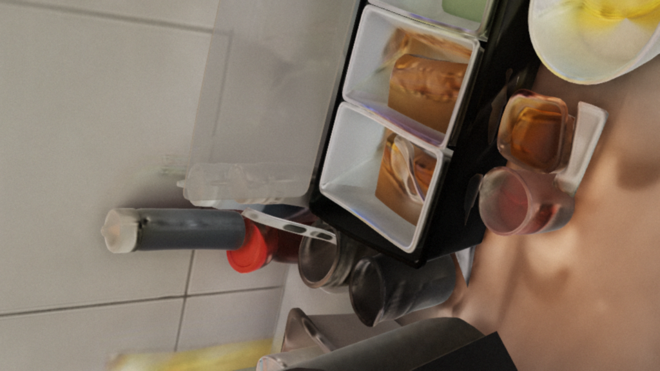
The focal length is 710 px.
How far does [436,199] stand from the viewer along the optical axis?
57.3cm

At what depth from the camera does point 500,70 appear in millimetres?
556

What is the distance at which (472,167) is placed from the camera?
1.917 feet

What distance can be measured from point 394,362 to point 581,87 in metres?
0.419

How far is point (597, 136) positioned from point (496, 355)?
0.341 m

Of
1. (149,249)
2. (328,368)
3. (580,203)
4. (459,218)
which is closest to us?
(328,368)

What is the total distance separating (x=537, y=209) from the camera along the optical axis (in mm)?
534

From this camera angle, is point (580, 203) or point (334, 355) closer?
point (334, 355)

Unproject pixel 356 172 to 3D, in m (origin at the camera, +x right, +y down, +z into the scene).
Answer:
(0.025, -0.012, 0.685)

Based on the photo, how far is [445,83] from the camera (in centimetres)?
58.2

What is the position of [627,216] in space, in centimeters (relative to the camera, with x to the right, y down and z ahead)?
(22.2, 2.3, 52.9)

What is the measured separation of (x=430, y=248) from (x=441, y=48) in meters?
0.173

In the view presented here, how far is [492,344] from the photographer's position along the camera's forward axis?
224mm

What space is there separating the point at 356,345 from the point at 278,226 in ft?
1.466

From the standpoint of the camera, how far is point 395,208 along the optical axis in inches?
25.74

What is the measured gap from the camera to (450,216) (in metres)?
0.588

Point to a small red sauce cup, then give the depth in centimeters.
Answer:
[524,209], 55.6 centimeters

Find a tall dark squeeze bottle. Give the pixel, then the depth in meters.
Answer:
(130, 237), 0.687 meters

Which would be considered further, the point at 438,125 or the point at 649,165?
the point at 438,125
